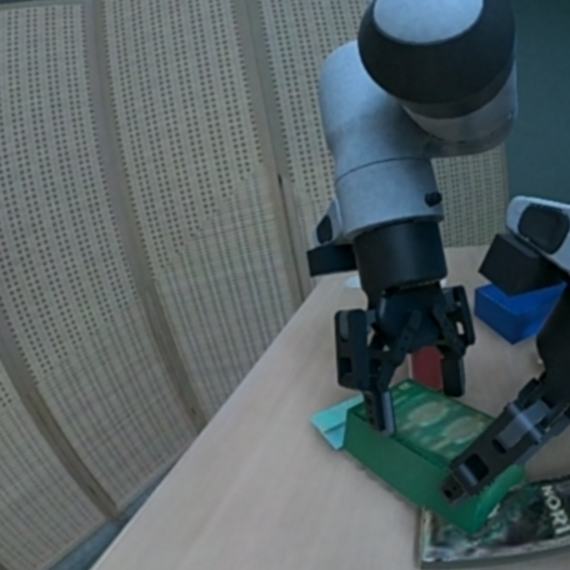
[request] Say the depth of the black snack packet at pixel (559, 529). (in mm)
[reply] Around 148mm.
[request] Work out whether pixel (394, 94) or pixel (100, 495) is the more distant one.
[reply] Pixel (100, 495).
[request] Tell me the depth offset from pixel (128, 160) to pixel (204, 416). (in mm)
[reply] Around 326mm.
[request] Could you estimate how much farther pixel (294, 98) is from the camera than pixel (164, 539)? (in mm)
[reply] Around 655mm.
[request] For this image, determine the depth of pixel (366, 478). (in mm)
[reply] Around 283mm.
